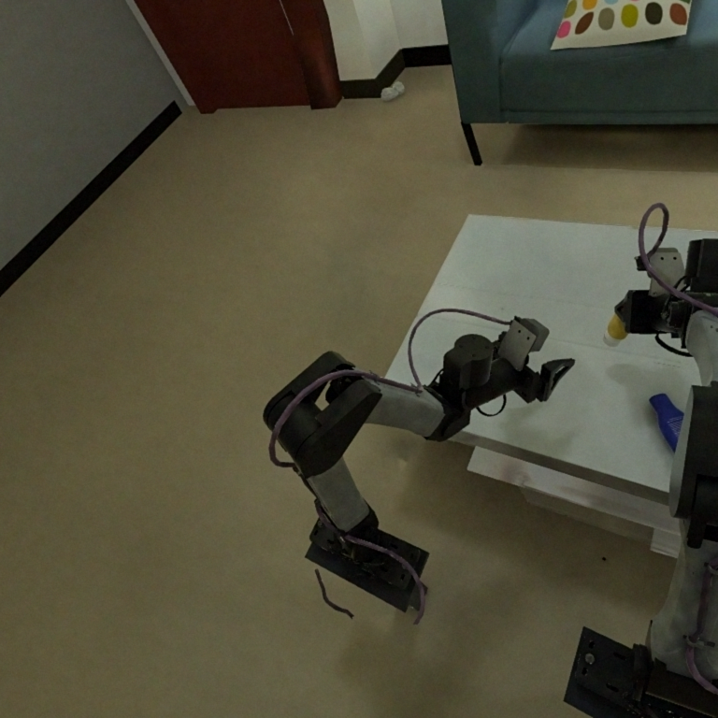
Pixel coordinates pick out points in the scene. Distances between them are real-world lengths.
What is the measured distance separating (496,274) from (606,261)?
232 millimetres

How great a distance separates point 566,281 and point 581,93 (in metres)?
0.868

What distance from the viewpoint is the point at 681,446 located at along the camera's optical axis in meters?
0.449

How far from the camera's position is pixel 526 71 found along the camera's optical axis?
5.184 ft

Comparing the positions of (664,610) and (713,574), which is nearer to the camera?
(713,574)

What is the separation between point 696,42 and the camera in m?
1.325

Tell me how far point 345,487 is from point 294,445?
6.19 inches

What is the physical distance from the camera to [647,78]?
4.707 feet

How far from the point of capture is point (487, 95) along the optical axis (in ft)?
5.632

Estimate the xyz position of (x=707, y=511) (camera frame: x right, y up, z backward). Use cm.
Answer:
(30.2, -13.3, -42.3)

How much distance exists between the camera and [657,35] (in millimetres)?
1340

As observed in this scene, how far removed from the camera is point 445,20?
5.175ft

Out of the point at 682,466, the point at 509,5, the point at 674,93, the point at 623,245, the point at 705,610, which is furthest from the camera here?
the point at 509,5

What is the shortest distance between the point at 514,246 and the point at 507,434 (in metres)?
0.499

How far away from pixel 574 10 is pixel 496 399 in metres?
1.245

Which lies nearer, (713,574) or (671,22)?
(713,574)

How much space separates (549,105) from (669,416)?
4.123 feet

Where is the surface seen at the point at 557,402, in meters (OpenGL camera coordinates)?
(0.377, -0.082, -0.925)

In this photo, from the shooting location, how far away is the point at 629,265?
1047 millimetres

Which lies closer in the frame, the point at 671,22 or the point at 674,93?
the point at 671,22

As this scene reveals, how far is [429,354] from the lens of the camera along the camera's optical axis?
1079 mm

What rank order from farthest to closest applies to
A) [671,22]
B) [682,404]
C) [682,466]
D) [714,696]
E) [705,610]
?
[671,22] → [682,404] → [714,696] → [705,610] → [682,466]

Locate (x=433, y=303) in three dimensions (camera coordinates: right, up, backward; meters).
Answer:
(0.177, 0.132, -1.159)
